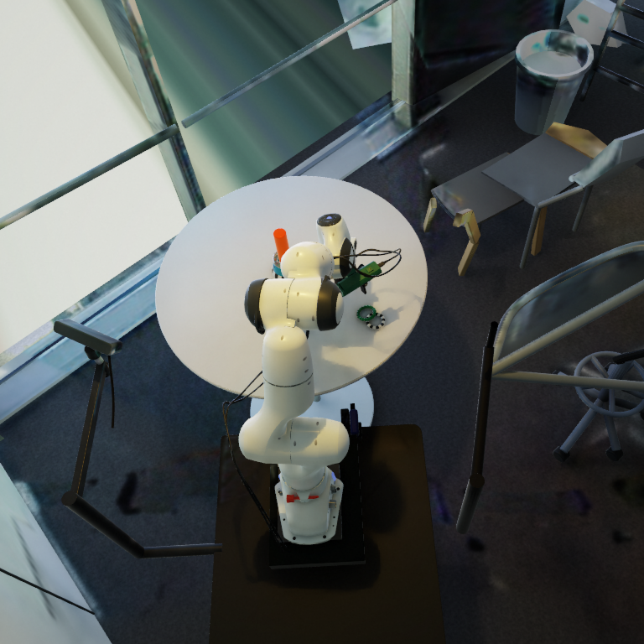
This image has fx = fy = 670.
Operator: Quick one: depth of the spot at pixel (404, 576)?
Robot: 5.7 ft
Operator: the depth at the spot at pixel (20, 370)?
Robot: 10.7 ft
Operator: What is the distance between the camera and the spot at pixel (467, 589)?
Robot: 8.4 ft
